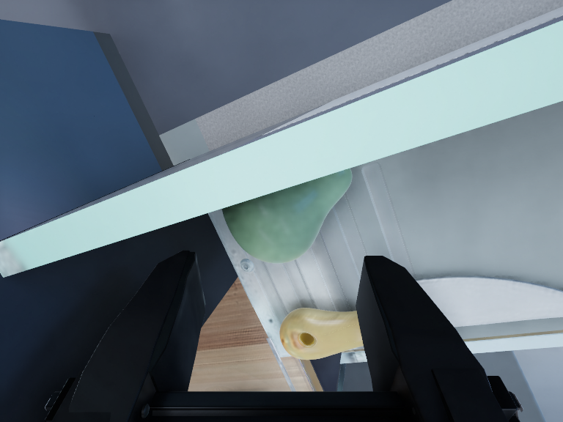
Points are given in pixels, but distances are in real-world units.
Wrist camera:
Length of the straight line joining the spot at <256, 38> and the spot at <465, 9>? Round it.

about 0.36 metres

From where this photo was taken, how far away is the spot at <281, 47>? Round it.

about 0.63 metres

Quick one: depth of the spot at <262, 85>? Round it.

about 0.66 metres

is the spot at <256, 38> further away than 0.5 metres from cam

yes

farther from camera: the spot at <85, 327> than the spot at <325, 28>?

no

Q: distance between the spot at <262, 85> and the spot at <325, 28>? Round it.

about 0.16 metres

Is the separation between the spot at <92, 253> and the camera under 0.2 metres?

yes

